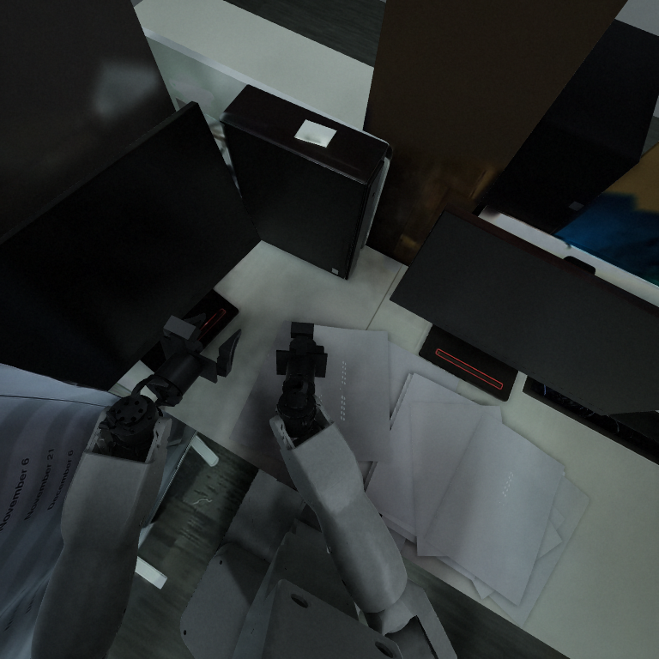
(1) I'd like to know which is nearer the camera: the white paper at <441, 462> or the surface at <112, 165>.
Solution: the surface at <112, 165>
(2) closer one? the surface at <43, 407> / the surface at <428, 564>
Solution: the surface at <43, 407>
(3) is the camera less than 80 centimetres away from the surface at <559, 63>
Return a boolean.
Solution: true
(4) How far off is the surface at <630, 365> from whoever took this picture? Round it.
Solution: 48 centimetres
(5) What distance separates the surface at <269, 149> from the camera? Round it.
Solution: 54 centimetres
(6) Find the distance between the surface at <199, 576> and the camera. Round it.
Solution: 121 centimetres
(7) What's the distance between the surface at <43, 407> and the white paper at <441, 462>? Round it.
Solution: 69 centimetres
